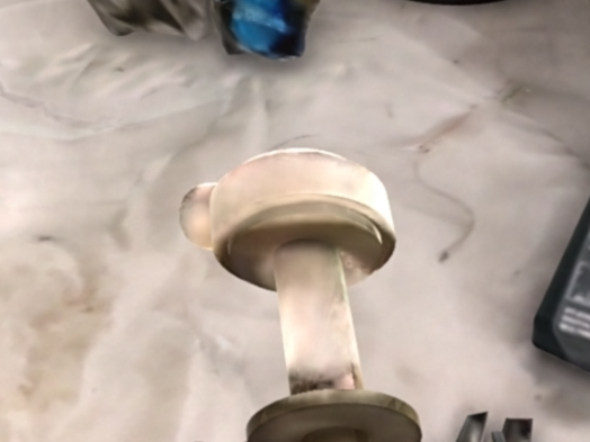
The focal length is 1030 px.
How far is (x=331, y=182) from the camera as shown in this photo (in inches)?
6.21

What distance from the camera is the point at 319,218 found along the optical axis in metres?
0.16

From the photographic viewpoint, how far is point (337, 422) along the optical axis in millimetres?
142

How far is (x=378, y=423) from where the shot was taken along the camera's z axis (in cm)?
14.3

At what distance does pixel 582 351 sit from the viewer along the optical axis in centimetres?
41.4

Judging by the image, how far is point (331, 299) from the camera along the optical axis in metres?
0.15

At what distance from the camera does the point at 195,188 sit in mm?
185

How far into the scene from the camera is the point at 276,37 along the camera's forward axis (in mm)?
548
